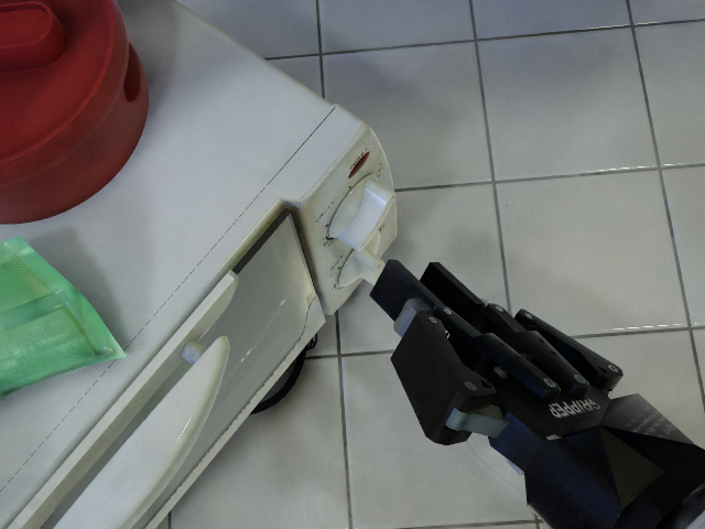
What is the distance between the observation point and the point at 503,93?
692 mm

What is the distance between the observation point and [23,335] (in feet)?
1.35

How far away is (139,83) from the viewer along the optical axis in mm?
451

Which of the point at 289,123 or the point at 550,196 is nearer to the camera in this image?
the point at 289,123

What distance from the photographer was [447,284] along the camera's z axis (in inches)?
19.51

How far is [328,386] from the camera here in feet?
2.06

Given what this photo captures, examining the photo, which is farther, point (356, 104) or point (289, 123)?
point (356, 104)

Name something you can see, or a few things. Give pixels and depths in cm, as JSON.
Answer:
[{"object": "green packet", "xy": [23, 330], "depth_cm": 41.1}]

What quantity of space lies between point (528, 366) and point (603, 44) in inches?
13.79

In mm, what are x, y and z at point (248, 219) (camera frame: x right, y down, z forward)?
(-48, -20, 448)

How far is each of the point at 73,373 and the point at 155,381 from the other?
0.118ft

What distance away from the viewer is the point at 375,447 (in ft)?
2.01

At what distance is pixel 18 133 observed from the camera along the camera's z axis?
1.331 feet

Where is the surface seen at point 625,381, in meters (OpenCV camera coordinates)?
(0.170, 0.073, 0.620)

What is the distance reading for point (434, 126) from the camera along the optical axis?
686mm

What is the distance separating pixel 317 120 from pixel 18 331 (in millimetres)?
165

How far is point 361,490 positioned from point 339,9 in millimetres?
346

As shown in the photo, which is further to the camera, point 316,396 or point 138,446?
point 316,396
